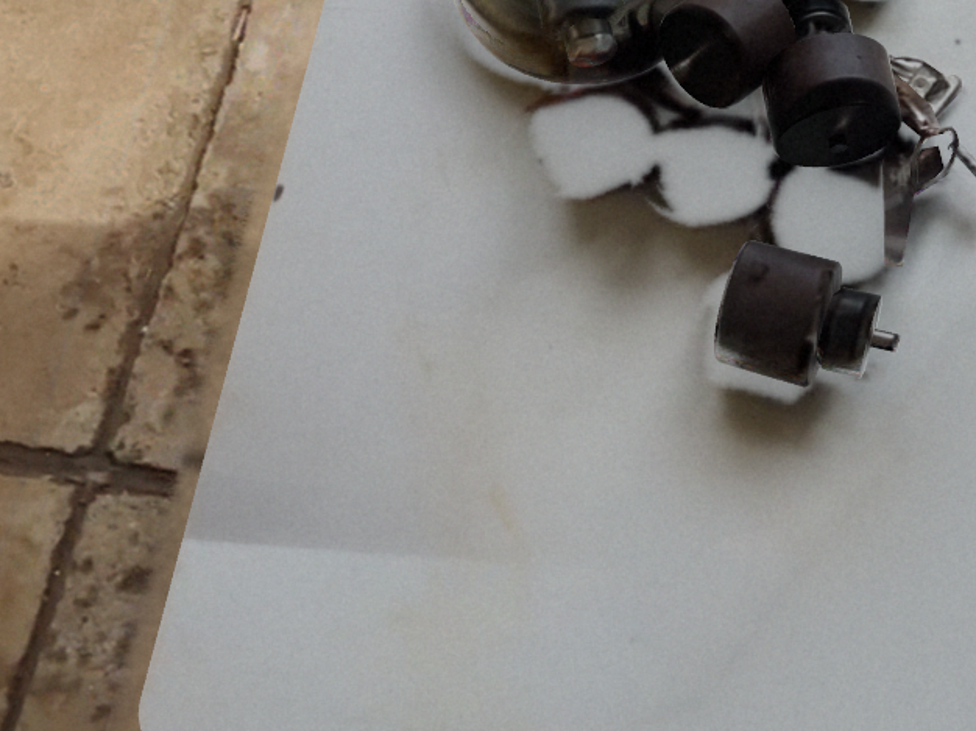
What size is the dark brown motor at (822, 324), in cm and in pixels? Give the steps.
Physical size ≈ 5.1 cm
Edge pixels: (722, 299), (899, 344)
Apparent size = sqrt((899 - 722)^2 + (344 - 299)^2) = 183 px
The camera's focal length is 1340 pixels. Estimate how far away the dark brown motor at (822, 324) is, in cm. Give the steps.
Distance from the camera = focal length * physical size / apparent size = 1340 * 5.1 / 183 = 37.3 cm
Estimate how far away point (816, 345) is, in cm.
36.6
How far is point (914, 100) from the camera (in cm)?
40.0
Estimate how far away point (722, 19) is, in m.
0.394
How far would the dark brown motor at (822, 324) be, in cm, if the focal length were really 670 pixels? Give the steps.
Distance from the camera = focal length * physical size / apparent size = 670 * 5.1 / 183 = 18.7 cm
